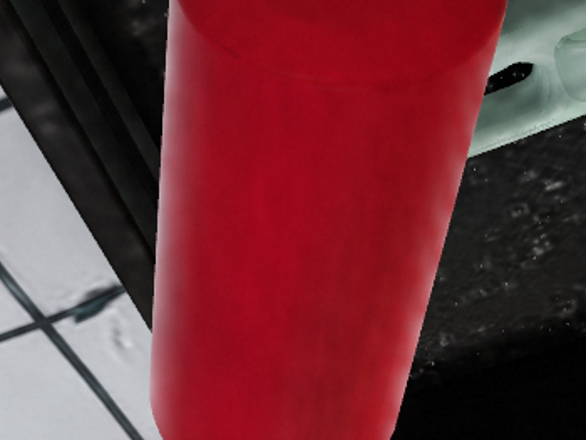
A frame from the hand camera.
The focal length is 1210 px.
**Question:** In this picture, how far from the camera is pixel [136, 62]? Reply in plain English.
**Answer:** Pixel [136, 62] sits about 189 mm away.

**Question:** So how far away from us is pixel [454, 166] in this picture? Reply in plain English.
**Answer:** Looks like 56 mm.

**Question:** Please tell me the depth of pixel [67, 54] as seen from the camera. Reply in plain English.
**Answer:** Around 164 mm.

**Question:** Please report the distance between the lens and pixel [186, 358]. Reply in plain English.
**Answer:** The camera is 67 mm from pixel [186, 358].

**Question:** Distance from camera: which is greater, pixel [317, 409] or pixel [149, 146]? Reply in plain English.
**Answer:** Pixel [149, 146], it's more distant.

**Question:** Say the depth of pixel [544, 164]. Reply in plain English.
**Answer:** Looks like 220 mm.

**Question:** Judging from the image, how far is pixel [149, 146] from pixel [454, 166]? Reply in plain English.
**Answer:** My estimate is 140 mm.

